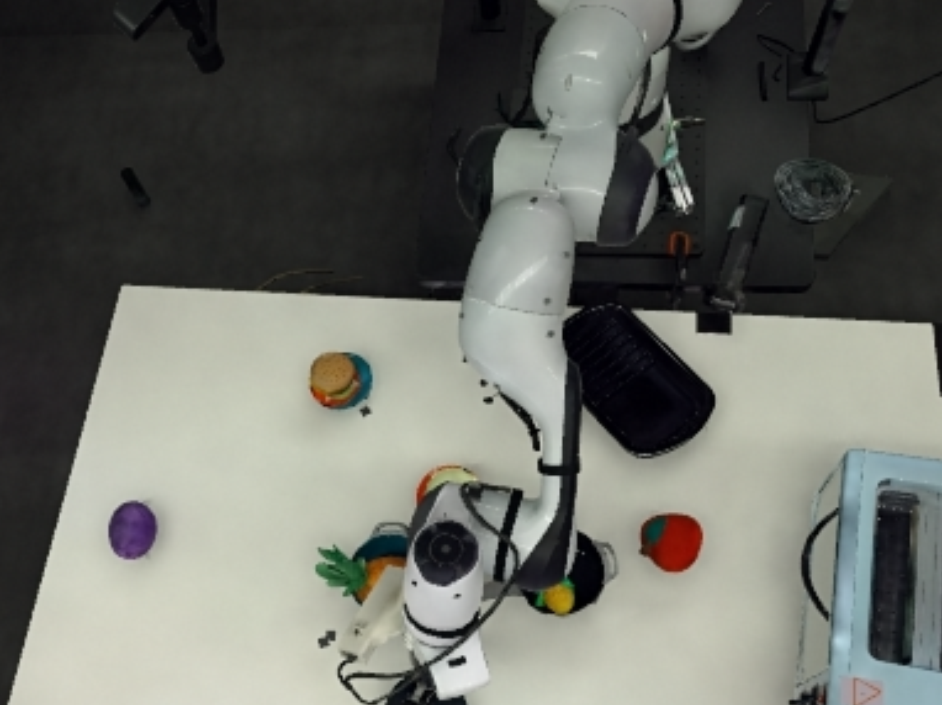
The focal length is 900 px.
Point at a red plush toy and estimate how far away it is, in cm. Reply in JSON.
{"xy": [676, 546], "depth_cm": 117.3}
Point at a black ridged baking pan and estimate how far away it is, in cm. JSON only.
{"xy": [610, 361], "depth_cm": 134.9}
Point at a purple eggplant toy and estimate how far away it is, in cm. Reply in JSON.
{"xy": [136, 521], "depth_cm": 133.9}
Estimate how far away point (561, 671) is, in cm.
121.9
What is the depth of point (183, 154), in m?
2.609
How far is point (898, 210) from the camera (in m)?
2.168
